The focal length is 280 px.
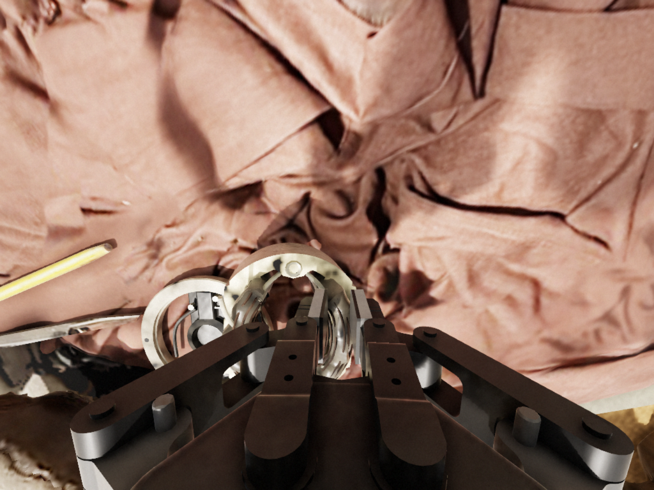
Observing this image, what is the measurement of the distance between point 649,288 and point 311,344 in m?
0.281

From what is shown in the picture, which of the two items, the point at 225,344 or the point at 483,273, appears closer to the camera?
the point at 225,344

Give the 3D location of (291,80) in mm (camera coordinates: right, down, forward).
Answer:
(-23, -108, 183)

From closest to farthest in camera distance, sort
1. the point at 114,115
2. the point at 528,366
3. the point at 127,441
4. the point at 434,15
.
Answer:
the point at 127,441 → the point at 434,15 → the point at 114,115 → the point at 528,366

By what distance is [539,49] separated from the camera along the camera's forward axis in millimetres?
179

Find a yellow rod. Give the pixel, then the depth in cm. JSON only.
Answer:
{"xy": [6, 291], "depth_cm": 22.6}

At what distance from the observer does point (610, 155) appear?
7.60 inches

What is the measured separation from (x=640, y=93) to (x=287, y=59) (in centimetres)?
23.6

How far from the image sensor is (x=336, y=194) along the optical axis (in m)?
0.205

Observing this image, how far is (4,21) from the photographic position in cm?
18.3

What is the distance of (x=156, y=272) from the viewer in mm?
233

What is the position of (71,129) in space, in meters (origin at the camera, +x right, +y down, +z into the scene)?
(-0.179, -0.080, 0.195)

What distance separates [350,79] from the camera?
0.180 meters

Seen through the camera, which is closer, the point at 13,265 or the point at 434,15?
the point at 434,15

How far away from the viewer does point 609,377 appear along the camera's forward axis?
0.777 ft

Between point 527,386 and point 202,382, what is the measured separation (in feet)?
0.305

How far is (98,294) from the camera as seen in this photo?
0.238 m

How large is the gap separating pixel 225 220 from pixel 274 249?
60 millimetres
